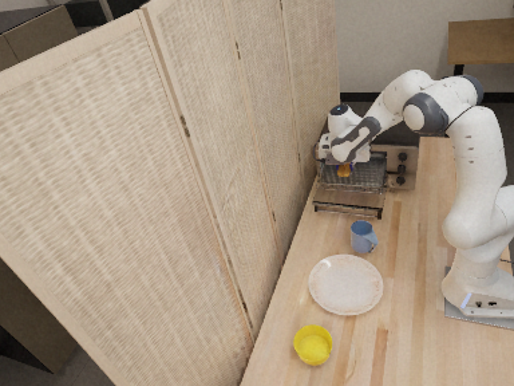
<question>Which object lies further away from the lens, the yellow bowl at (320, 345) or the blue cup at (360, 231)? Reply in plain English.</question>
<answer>The blue cup, it's more distant.</answer>
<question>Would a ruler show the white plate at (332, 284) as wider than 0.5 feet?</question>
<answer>yes</answer>
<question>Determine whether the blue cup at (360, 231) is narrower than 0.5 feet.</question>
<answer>yes</answer>
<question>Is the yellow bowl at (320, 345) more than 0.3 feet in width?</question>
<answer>yes</answer>
